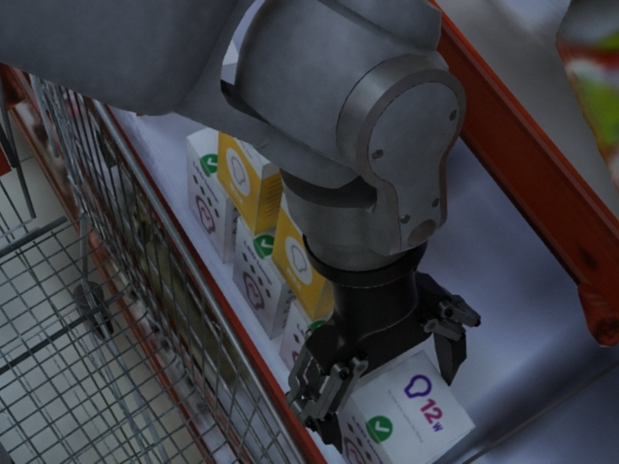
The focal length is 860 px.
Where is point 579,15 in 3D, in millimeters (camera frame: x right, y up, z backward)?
(143, 115, -454)

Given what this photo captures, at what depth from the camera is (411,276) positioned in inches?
19.16

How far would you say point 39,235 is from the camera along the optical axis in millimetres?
1082

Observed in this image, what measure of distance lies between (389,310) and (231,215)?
0.774 ft

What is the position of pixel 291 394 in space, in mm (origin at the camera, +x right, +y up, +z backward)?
(-11, -102, -542)

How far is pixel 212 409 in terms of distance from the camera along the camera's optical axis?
3.120 ft

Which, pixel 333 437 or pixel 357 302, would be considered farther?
pixel 333 437

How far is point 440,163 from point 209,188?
338 mm

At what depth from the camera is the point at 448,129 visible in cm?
36.9

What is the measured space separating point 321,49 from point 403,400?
1.050 ft

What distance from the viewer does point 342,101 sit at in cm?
35.4

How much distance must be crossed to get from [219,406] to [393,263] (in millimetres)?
509

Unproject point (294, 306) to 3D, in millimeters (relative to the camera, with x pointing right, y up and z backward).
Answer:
(-11, -55, -629)

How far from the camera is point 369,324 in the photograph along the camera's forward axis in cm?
49.3

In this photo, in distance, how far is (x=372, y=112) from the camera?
343mm

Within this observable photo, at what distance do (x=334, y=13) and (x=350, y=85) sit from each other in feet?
0.100

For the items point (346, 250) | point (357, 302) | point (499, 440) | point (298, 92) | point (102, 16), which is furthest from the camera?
point (499, 440)

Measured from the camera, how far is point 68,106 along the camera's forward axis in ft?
3.830

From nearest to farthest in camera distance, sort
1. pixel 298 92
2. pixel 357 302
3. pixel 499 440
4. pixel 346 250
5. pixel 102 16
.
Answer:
pixel 102 16 < pixel 298 92 < pixel 346 250 < pixel 357 302 < pixel 499 440

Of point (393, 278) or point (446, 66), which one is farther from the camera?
point (393, 278)

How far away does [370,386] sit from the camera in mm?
603

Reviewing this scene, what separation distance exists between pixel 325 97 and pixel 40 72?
0.112 m
